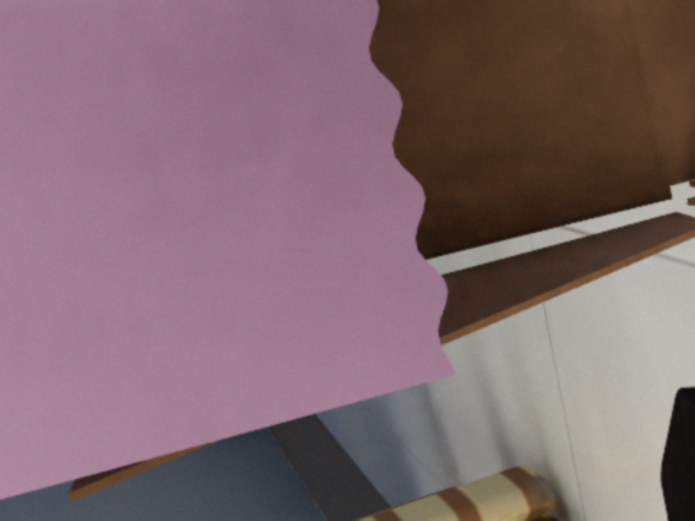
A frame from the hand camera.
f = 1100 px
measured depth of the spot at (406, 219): 17.6 centimetres
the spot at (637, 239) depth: 27.1 centimetres
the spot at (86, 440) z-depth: 17.2 centimetres
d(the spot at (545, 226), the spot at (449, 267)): 81.6 centimetres
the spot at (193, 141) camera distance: 17.0 centimetres
